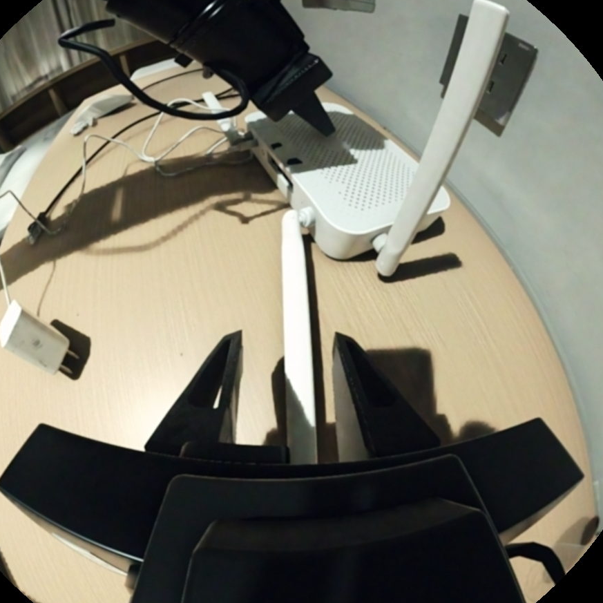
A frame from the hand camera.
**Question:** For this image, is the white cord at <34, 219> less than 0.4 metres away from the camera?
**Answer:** yes

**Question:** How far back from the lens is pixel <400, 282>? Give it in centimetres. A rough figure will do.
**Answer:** roughly 19 centimetres

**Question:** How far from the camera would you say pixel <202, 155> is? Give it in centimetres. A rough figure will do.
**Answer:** roughly 25 centimetres

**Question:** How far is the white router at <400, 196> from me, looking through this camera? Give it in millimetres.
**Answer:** roughly 181 millimetres

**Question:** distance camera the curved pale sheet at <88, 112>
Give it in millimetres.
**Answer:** roughly 333 millimetres

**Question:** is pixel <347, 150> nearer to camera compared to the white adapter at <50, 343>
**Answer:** no

